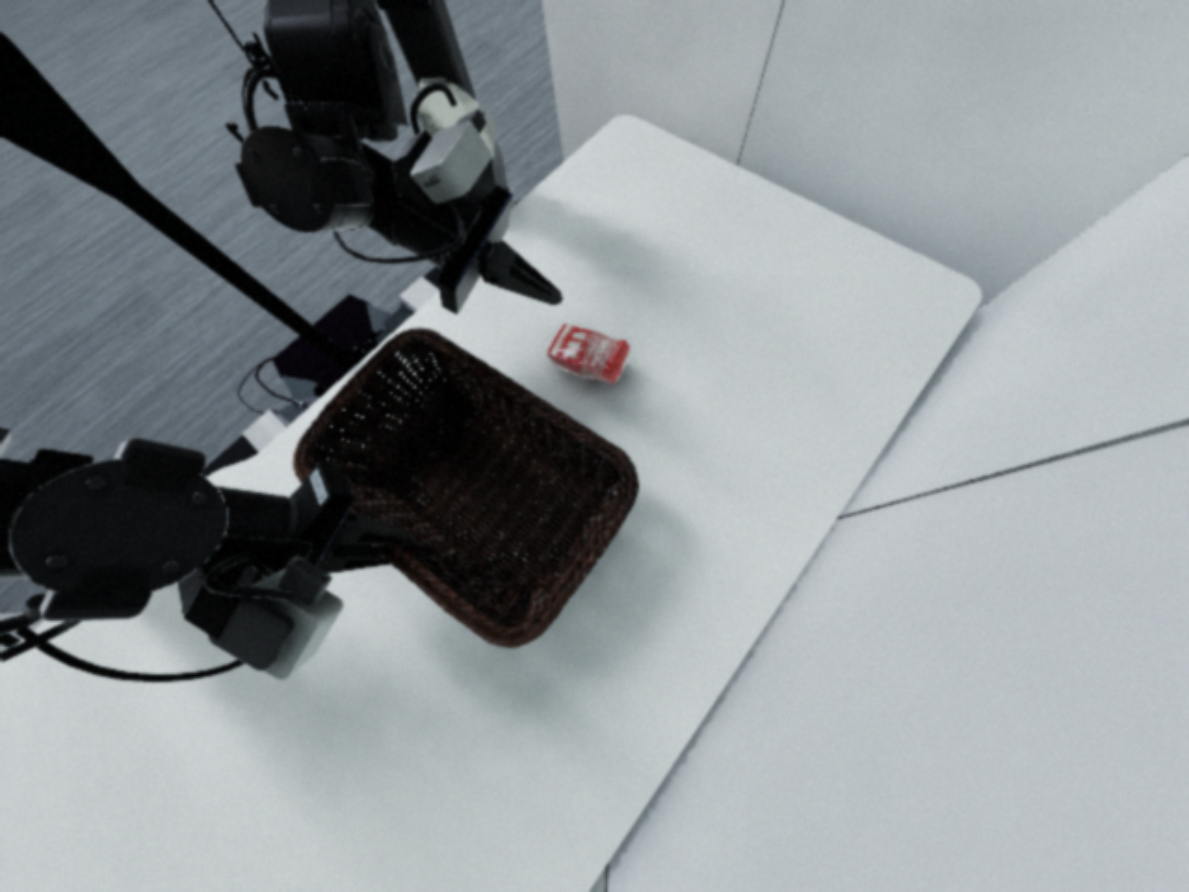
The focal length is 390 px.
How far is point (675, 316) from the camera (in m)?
0.50
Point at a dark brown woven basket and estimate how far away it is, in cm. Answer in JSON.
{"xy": [541, 528], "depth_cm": 41.4}
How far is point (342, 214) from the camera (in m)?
0.26
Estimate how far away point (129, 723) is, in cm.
39.0
